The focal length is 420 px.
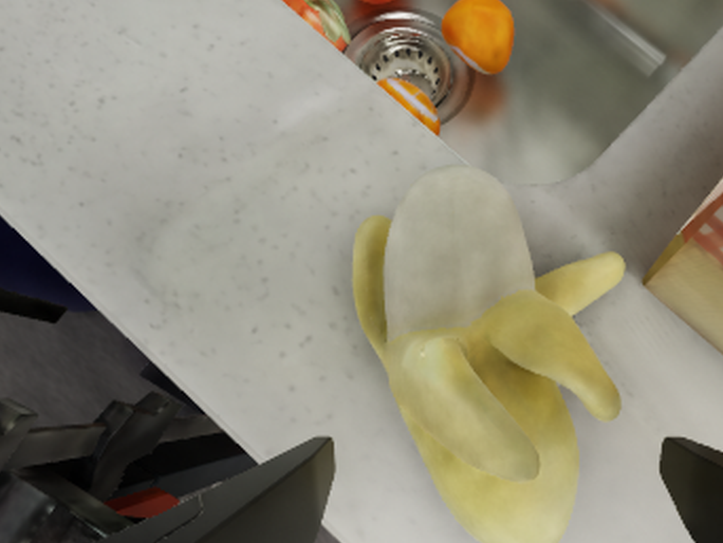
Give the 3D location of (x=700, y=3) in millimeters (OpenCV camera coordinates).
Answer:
(263, -203, 304)

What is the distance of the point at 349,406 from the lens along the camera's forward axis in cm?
16.6

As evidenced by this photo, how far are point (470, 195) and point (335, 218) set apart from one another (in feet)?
0.26

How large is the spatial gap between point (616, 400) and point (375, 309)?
3.32 inches

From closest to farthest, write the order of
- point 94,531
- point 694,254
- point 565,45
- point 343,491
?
1. point 694,254
2. point 343,491
3. point 94,531
4. point 565,45

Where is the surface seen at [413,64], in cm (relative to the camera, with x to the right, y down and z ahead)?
(5.9, -18.5, 42.2)

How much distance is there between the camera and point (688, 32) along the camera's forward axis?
12.70 inches

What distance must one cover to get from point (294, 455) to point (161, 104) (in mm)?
181

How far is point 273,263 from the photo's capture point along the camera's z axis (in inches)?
7.47

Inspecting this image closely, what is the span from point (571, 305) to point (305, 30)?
17.4cm

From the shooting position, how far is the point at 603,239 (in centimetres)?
17.1

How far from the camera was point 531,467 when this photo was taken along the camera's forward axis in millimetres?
78

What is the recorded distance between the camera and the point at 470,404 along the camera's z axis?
8.9cm

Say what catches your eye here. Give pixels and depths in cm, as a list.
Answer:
- plush orange [476, 45]: 33.6 cm

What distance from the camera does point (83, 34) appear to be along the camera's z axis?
0.776 ft

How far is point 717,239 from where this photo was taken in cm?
9.8

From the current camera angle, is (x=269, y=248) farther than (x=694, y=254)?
Yes

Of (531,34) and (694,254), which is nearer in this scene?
(694,254)
